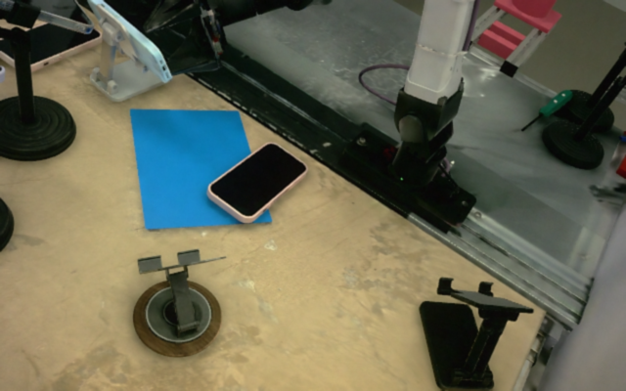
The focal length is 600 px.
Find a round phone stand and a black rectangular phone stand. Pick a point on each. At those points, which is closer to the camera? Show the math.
Round phone stand: at (179, 330), depth ≈ 62.6 cm
Black rectangular phone stand: at (460, 334), depth ≈ 73.6 cm
Comparison: 62.6 < 73.6
Answer: round phone stand
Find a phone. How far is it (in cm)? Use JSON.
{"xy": [255, 184], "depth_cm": 80.9}
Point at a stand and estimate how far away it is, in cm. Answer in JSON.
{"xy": [588, 150], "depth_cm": 105.7}
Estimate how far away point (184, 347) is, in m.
0.632
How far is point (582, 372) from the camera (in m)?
0.671
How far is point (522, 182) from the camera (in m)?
0.979
